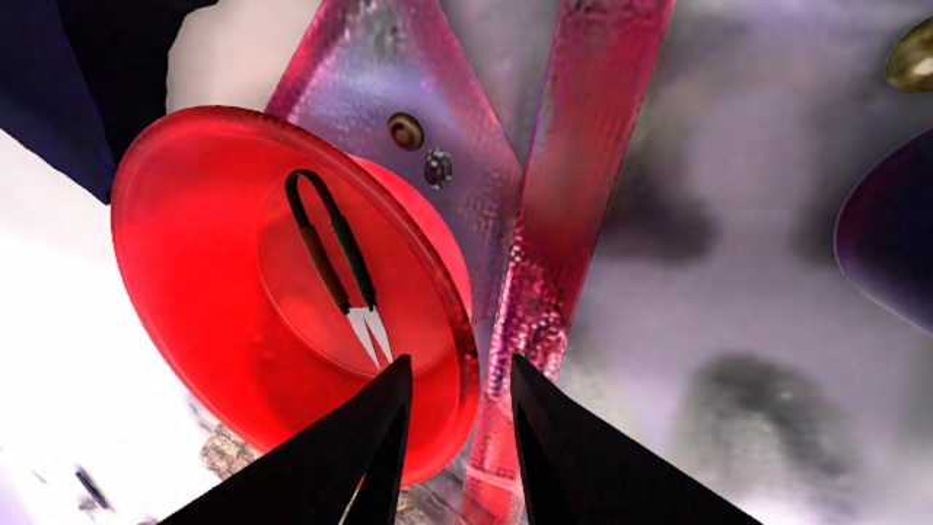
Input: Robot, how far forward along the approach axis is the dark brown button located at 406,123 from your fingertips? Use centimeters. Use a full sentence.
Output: Moving straight along its axis, the tool tip reaches the level of the dark brown button located at 406,123 after 4.3 centimeters.
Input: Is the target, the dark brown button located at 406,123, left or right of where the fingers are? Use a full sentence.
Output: Relative to the end effector, the dark brown button located at 406,123 falls on the left.
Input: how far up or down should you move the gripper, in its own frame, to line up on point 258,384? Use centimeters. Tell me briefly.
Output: The gripper should go 5.0 centimeters down.
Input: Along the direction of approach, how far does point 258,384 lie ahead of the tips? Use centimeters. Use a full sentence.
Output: In the pointing direction, the distance still to close between the jaws and point 258,384 is 4.7 centimeters.
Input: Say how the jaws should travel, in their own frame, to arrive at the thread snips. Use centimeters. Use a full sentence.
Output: For the jaws to reach the thread snips, they need to travel 6.4 centimeters to the left, 1.0 centimeters up and 5.7 centimeters forward.
